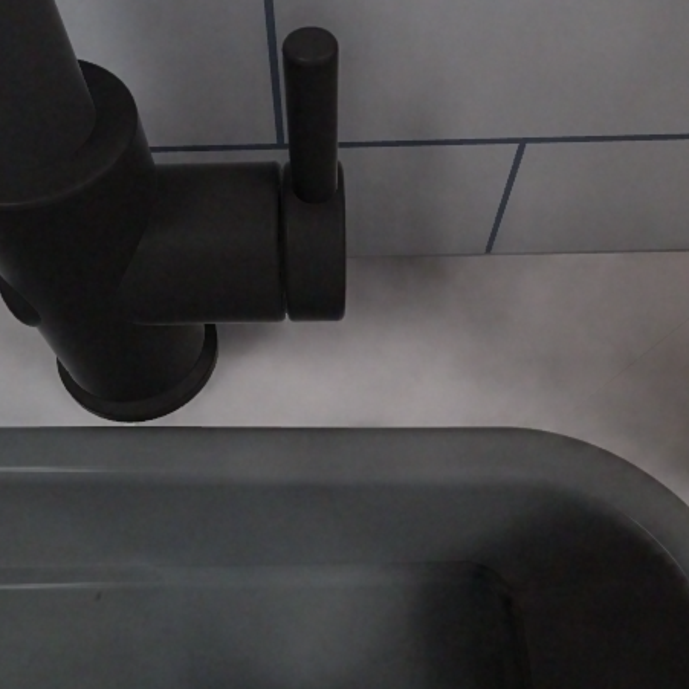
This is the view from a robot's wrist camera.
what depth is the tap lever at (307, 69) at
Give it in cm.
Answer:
8.8 centimeters
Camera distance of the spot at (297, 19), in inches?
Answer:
4.5 inches
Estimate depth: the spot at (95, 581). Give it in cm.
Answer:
18.6 centimeters
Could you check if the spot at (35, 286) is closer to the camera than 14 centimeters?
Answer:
yes
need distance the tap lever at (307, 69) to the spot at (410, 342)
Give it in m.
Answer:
0.080 meters
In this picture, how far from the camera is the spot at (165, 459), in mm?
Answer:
135 millimeters
